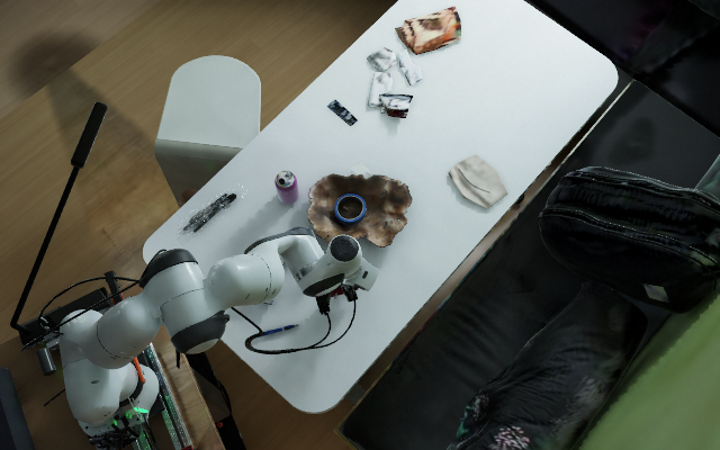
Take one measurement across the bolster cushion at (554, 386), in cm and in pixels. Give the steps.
Physical size ≈ 27.3 cm
Edges: (515, 358), (595, 415)
Size in the image = √((595 − 515)² + (415 − 358)²) = 98 px
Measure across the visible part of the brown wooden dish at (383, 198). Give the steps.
Physical size ≈ 28.3 cm
Edges: (310, 204), (404, 213)
Size in the image = √((404 − 310)² + (213 − 204)²) = 94 px
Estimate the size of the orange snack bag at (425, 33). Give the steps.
Physical size ≈ 21.5 cm
Edges: (401, 40), (461, 23)
Size in the image = √((461 − 401)² + (40 − 23)²) = 62 px
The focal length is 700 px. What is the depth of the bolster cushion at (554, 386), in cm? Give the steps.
Distance from the camera = focal length × physical size ÷ size in the image = 700 × 27.3 ÷ 98 = 195.0 cm
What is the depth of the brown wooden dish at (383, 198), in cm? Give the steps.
Distance from the camera = focal length × physical size ÷ size in the image = 700 × 28.3 ÷ 94 = 210.7 cm
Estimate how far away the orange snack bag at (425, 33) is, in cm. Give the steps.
Distance from the camera = focal length × physical size ÷ size in the image = 700 × 21.5 ÷ 62 = 242.7 cm
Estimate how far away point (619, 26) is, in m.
2.66
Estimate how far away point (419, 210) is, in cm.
214.9
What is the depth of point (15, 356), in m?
1.98
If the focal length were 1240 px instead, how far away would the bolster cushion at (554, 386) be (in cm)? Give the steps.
Distance from the camera = focal length × physical size ÷ size in the image = 1240 × 27.3 ÷ 98 = 345.4 cm
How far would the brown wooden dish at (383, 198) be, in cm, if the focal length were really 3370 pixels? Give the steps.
Distance from the camera = focal length × physical size ÷ size in the image = 3370 × 28.3 ÷ 94 = 1014.6 cm
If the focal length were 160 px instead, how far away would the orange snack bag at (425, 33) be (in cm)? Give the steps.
Distance from the camera = focal length × physical size ÷ size in the image = 160 × 21.5 ÷ 62 = 55.5 cm
